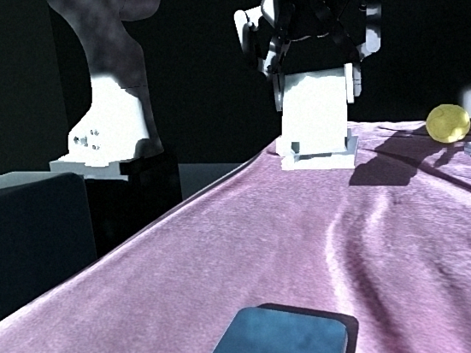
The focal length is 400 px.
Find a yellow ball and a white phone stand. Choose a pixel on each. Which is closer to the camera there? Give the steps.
Yellow ball: at (450, 115), depth ≈ 68.5 cm
White phone stand: at (323, 97), depth ≈ 39.1 cm
Comparison: 39.1 < 68.5
Answer: white phone stand
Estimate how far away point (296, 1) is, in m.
0.377
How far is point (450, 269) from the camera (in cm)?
31.0
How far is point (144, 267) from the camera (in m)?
0.363
